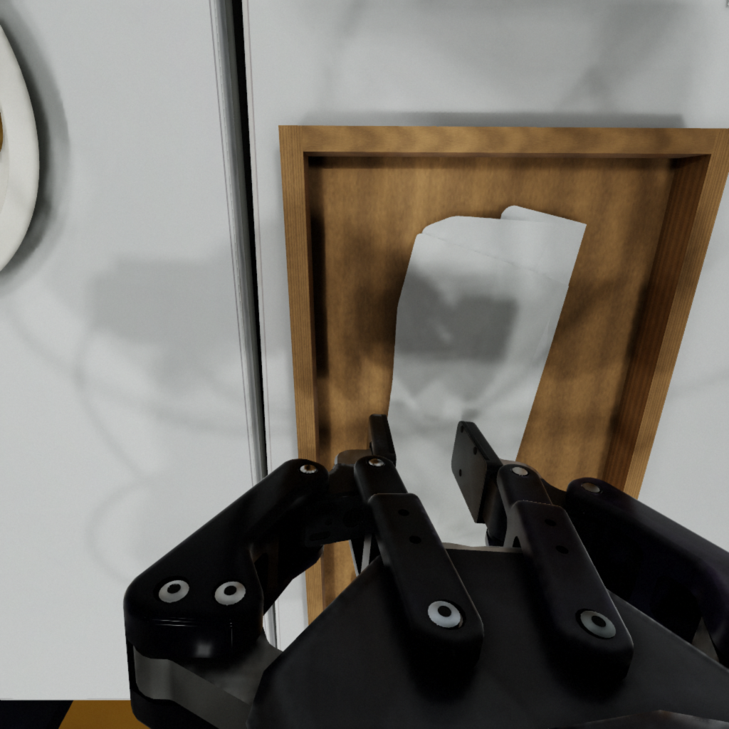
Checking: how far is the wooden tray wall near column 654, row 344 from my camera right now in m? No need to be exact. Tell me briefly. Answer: Around 0.18 meters.
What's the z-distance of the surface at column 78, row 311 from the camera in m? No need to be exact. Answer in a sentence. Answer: The depth is 0.19 meters.
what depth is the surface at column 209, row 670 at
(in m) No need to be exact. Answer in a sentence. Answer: It's about 0.07 meters away.
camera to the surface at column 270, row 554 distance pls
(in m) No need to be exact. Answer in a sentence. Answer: That's 0.10 meters.
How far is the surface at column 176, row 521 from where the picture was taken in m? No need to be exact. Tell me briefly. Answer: 0.23 meters from the camera.
